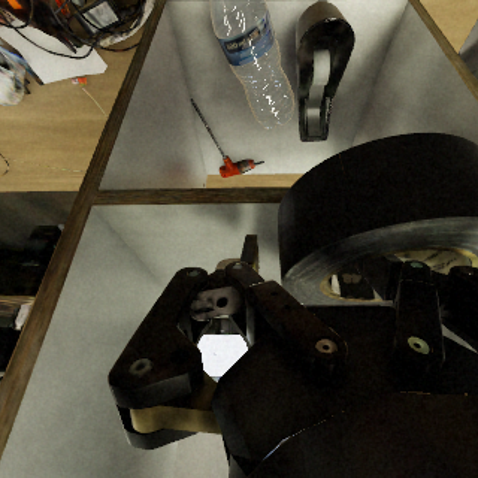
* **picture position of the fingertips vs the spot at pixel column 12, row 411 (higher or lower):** higher
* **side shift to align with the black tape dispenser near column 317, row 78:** right by 5 cm
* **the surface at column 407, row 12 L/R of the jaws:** right
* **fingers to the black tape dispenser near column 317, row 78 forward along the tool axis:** 23 cm
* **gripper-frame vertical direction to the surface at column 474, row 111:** up
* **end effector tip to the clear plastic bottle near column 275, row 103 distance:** 27 cm
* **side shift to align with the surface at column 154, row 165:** left by 13 cm
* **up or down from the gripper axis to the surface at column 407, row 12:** up
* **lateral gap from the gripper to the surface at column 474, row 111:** right by 15 cm
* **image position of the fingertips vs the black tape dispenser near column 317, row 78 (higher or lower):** lower
